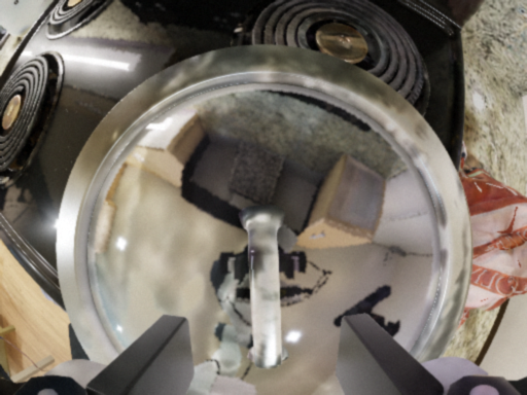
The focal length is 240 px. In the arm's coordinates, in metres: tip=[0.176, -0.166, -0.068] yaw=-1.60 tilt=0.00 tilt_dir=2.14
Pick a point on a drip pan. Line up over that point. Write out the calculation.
Drip pan: pixel (56, 82)
Where the gripper would land: (264, 313)
Gap right in the picture ≈ -0.324 m
Gap up in the picture ≈ 0.236 m
Picture right, in the arm's axes = (cos(yaw), sin(yaw)) = (cos(-1.60), sin(-1.60)) = (-0.029, -1.000)
Picture up, in the arm's axes = (-sin(yaw), cos(yaw)) = (1.000, -0.029)
Move = gap right * picture right + gap up * picture up = -0.324 * (-0.029, -1.000) + 0.236 * (1.000, -0.029) = (0.245, 0.317) m
New position = tip + move = (0.176, -0.166) + (0.245, 0.317) = (0.421, 0.151) m
Length of the move = sqrt(0.245^2 + 0.317^2) = 0.401 m
Lined up to begin with (within 0.02 m)? 0.401 >= 0.02, so no
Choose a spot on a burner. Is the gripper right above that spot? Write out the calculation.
Burner: pixel (339, 47)
Where the gripper would land: (264, 313)
Gap right in the picture ≈ 0.074 m
Gap up in the picture ≈ 0.203 m
Picture right, in the arm's axes = (cos(yaw), sin(yaw)) = (cos(-1.60), sin(-1.60)) = (-0.029, -1.000)
Picture up, in the arm's axes = (-sin(yaw), cos(yaw)) = (1.000, -0.029)
Move = gap right * picture right + gap up * picture up = 0.074 * (-0.029, -1.000) + 0.203 * (1.000, -0.029) = (0.201, -0.080) m
New position = tip + move = (0.176, -0.166) + (0.201, -0.080) = (0.377, -0.246) m
Length of the move = sqrt(0.201^2 + (-0.080)^2) = 0.216 m
Lined up (within 0.02 m)? 0.216 >= 0.02, so no
